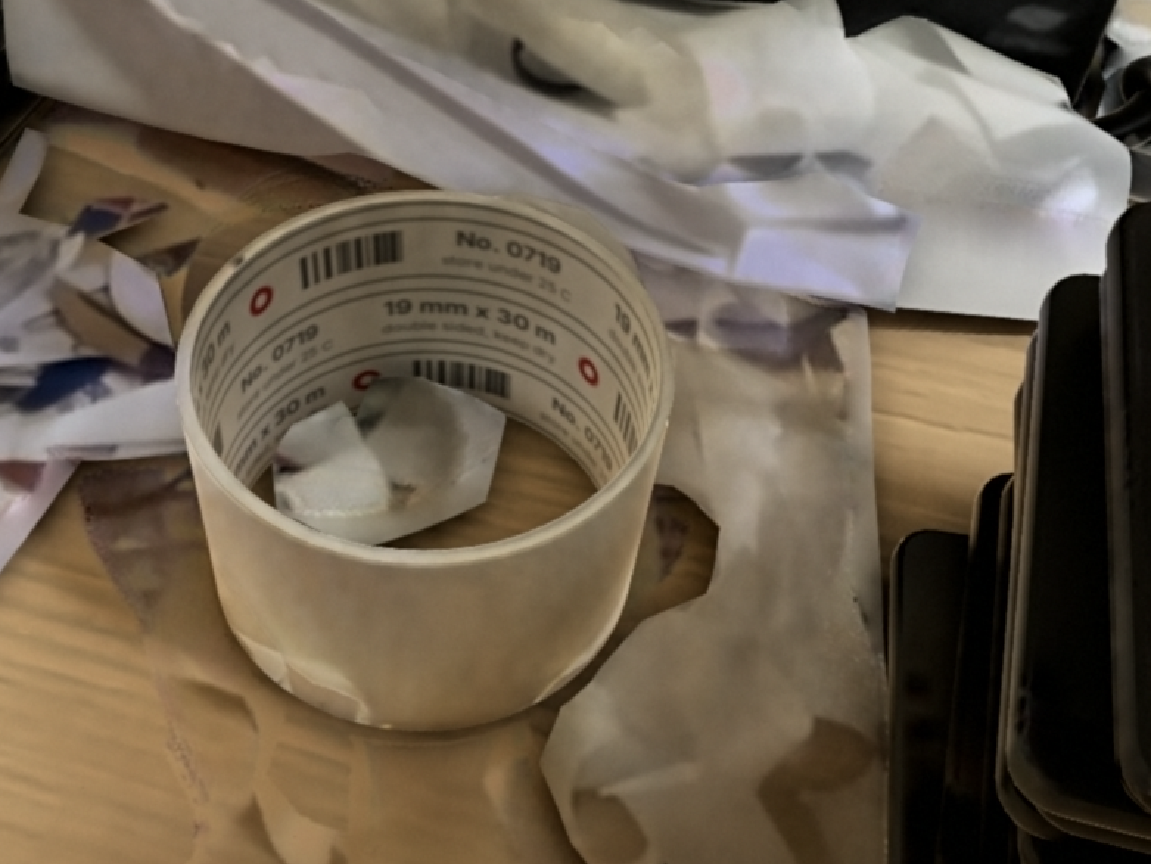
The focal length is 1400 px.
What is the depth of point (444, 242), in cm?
27.6
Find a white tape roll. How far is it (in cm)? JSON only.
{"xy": [296, 298], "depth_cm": 27.6}
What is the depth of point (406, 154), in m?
0.309
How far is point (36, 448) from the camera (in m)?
0.300
